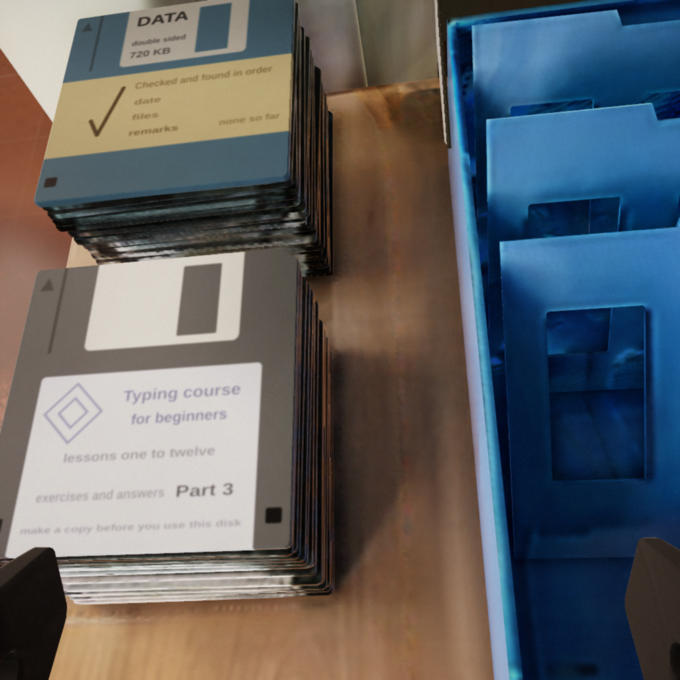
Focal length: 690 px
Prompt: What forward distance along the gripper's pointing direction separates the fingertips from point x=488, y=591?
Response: 8.1 cm

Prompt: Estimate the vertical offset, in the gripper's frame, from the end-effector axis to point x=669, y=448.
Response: down: 4.1 cm

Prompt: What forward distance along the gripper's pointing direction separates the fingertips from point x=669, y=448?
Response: 9.6 cm

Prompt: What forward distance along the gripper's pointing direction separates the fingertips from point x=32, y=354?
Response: 11.6 cm

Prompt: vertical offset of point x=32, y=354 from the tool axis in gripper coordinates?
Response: down: 2.0 cm

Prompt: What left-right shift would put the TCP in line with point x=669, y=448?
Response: right: 9.8 cm

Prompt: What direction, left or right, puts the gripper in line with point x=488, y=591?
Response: right

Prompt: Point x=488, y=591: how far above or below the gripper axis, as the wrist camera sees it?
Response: down: 8.5 cm

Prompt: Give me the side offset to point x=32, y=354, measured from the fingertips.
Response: left: 10.2 cm

